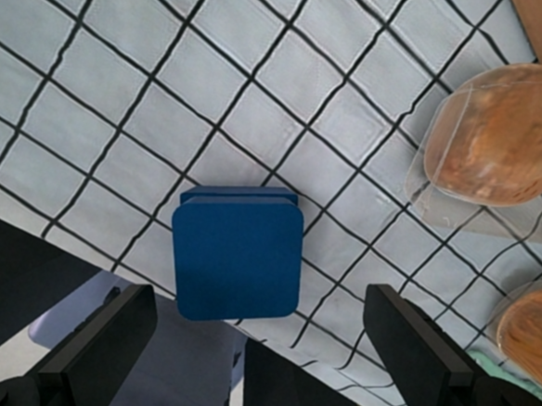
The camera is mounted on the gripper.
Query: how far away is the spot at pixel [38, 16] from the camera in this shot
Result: About 12.1 centimeters
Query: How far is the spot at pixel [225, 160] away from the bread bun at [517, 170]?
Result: About 16.1 centimeters
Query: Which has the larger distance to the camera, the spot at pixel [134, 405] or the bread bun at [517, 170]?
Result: The spot at pixel [134, 405]
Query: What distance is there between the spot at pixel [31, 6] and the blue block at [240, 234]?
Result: About 17.7 centimeters
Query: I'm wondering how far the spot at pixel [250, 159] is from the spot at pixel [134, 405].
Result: About 27.0 centimeters
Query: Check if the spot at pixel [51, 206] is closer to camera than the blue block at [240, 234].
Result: No
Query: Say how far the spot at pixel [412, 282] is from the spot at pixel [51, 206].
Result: About 27.3 centimeters
